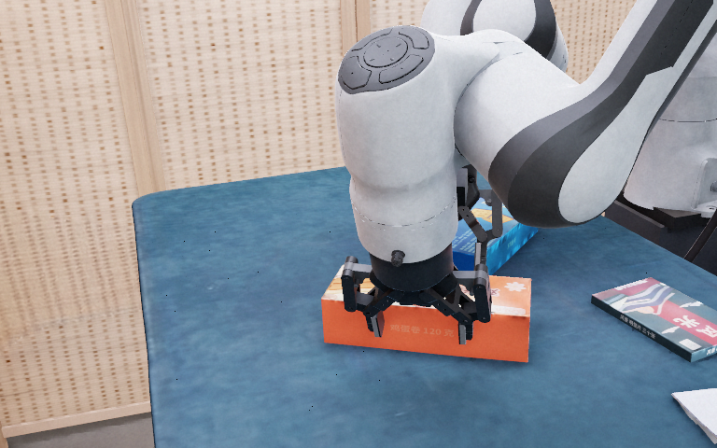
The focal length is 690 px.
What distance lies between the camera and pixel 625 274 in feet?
2.988

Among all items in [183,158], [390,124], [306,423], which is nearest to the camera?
[390,124]

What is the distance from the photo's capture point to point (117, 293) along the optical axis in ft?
5.602

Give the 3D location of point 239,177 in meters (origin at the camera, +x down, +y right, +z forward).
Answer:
(-0.113, -0.290, 1.679)

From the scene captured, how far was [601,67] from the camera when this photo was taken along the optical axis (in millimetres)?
447

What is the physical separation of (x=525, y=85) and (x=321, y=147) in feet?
4.072

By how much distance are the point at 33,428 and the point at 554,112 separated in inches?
67.96

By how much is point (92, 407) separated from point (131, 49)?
0.930 meters

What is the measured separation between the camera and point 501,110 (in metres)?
0.479

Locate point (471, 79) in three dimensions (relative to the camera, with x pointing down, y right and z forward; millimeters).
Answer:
(-106, 84, 508)

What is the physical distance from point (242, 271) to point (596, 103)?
63.3 centimetres

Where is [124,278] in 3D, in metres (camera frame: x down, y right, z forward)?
(0.135, -0.577, 1.699)

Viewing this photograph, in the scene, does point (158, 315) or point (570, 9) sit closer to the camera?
point (158, 315)

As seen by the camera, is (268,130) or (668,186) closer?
(668,186)

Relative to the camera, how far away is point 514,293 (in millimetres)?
756

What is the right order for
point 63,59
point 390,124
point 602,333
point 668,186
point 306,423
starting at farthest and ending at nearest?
1. point 63,59
2. point 668,186
3. point 602,333
4. point 306,423
5. point 390,124

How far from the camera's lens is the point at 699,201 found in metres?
1.059

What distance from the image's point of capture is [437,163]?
507mm

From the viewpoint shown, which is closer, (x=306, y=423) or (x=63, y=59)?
(x=306, y=423)

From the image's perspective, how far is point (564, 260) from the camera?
95.7 centimetres

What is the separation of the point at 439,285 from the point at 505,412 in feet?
0.466

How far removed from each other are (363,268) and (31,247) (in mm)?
1226

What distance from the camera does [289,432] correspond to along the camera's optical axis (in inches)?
25.37
